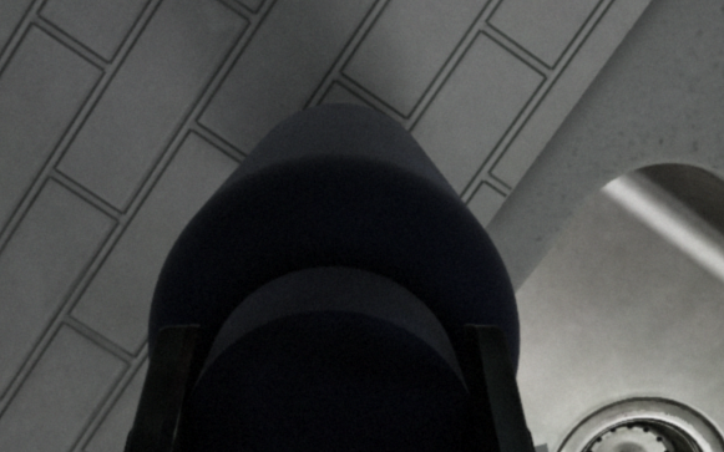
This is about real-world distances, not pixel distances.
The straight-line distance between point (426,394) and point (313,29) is 0.260 metres.
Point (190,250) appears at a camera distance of 0.162 metres.
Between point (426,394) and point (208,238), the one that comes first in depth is point (426,394).
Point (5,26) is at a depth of 0.359 metres.
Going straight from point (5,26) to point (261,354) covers 0.285 metres.
